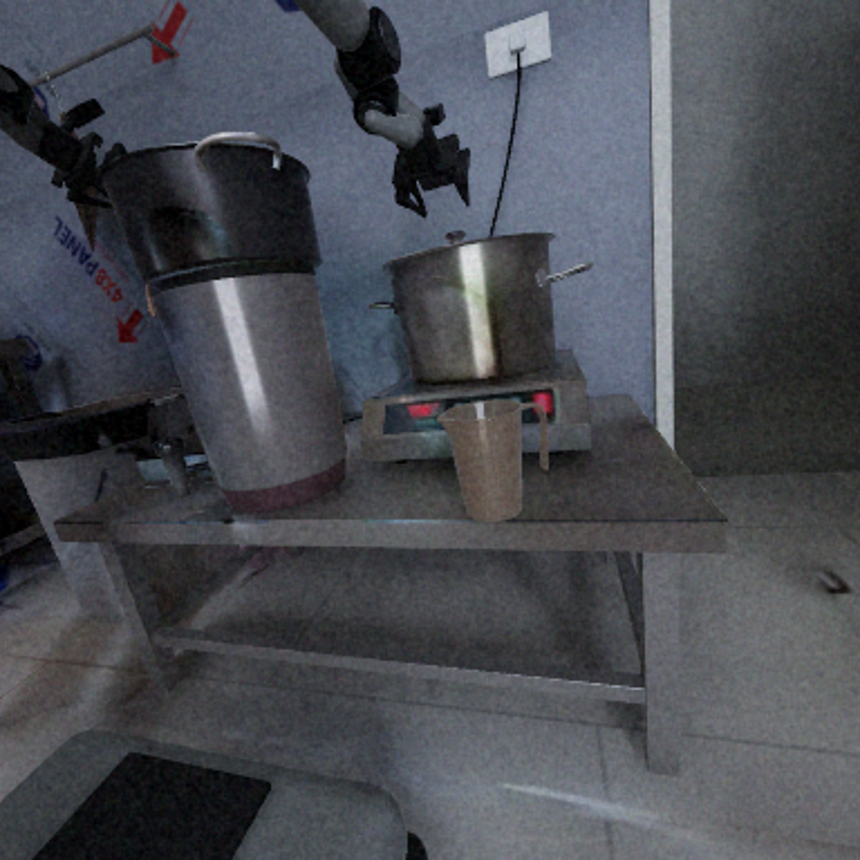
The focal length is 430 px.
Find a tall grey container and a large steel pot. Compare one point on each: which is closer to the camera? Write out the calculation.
Tall grey container: at (234, 363), depth ≈ 56.2 cm
Large steel pot: at (469, 334), depth ≈ 71.3 cm
Compare the depths: 56.2 < 71.3
Closer to the camera: tall grey container
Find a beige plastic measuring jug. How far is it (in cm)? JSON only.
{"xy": [498, 431], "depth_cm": 45.9}
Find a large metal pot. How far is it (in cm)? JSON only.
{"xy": [207, 189], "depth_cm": 49.8}
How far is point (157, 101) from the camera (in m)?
1.072
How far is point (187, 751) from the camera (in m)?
0.509
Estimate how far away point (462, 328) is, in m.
0.712
